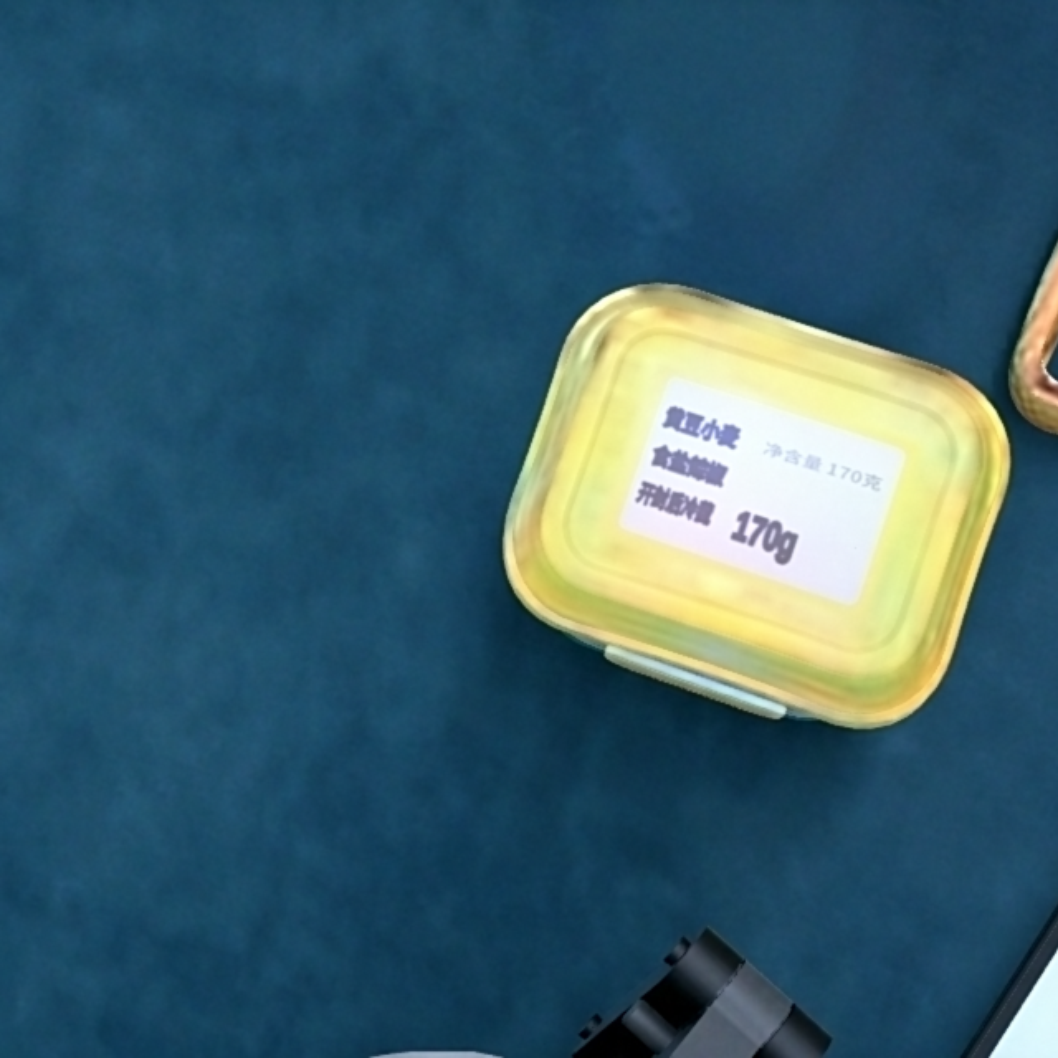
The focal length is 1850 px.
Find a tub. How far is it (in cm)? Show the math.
Position in the image: (718, 463)
Opposite edges: (534, 436), (973, 581)
Size in pixels = √((973 - 534)² + (581 - 436)²) = 462 px
Physical size ≈ 8.9 cm
Depth = focal length · physical size / size in pixels = 1850 · 8.9 / 462 = 35.6 cm
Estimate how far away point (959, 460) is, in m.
0.353
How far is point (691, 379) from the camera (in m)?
0.364
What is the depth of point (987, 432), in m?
0.358
